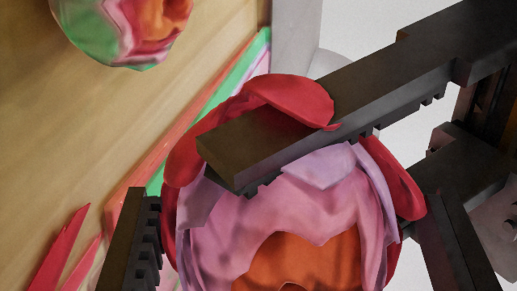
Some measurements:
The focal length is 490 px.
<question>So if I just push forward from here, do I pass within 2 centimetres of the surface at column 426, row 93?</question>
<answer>No</answer>
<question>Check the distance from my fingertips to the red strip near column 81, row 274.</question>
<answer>15.8 centimetres</answer>
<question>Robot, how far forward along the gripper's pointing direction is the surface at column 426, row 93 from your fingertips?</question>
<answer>1.1 centimetres</answer>
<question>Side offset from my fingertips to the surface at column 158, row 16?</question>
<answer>4.2 centimetres to the left</answer>
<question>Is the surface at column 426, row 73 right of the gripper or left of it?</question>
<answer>Right</answer>
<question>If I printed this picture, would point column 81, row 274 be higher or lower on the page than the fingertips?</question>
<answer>Lower</answer>
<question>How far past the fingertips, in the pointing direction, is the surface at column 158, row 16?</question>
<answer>8.5 centimetres</answer>
